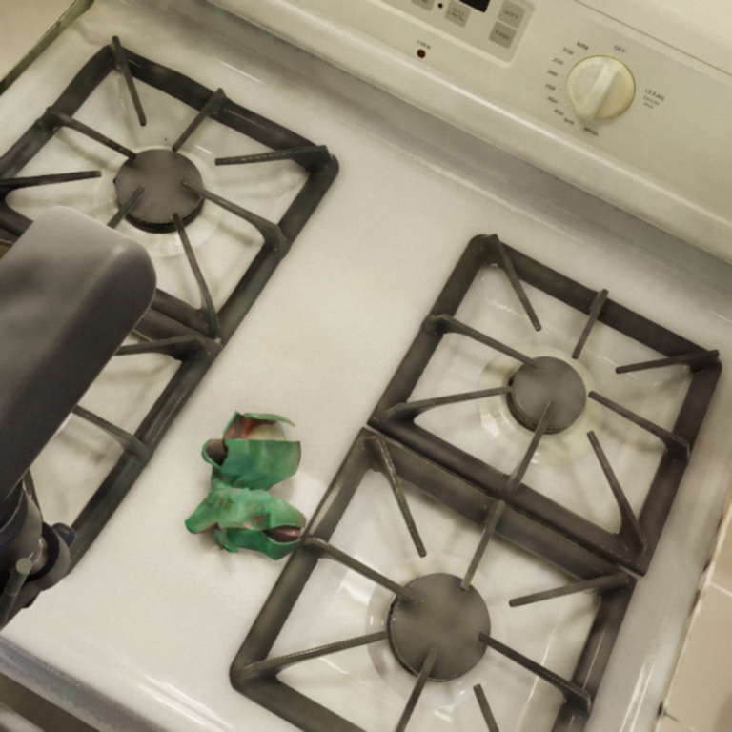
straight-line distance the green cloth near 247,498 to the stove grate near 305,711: 16.1 cm.
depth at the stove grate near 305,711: 64.1 cm.
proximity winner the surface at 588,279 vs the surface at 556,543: The surface at 556,543.
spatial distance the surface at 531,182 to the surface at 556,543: 34.1 cm.
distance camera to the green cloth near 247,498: 67.7 cm.
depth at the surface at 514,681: 70.1 cm.
